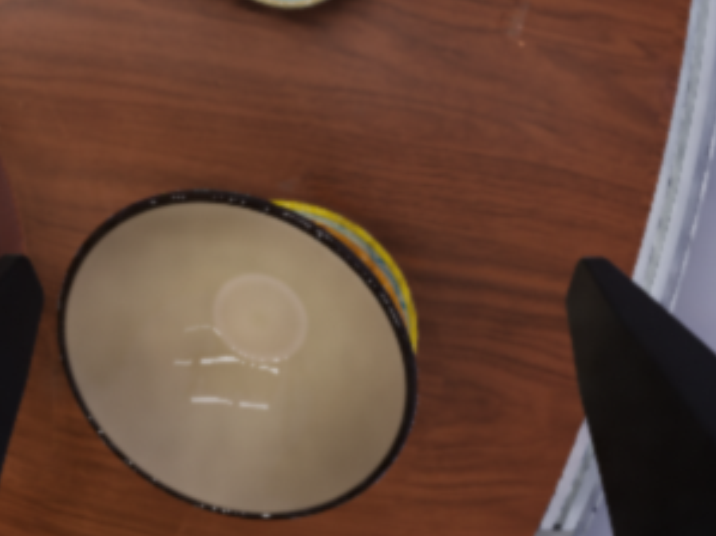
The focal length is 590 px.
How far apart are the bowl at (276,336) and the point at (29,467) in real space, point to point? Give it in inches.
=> 8.6 in
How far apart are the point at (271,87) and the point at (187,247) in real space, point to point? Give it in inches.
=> 4.4 in
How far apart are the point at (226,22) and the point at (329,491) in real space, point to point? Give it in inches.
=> 8.8 in
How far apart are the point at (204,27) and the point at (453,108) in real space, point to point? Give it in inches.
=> 5.3 in
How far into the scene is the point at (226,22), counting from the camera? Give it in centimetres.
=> 27.3 cm
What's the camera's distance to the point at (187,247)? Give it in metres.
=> 0.212 m
